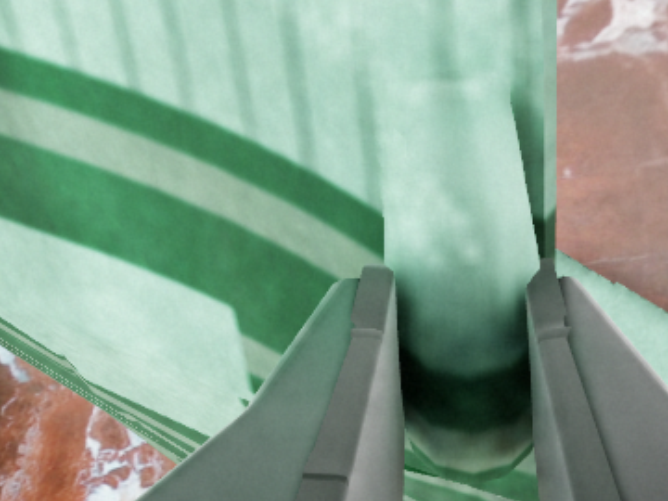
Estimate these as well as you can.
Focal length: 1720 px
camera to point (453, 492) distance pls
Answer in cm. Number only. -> 19.9
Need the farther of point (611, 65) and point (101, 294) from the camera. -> point (611, 65)
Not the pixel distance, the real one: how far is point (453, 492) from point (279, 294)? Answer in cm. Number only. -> 3.6
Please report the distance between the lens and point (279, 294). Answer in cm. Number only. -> 18.1
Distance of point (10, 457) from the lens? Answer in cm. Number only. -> 57.2
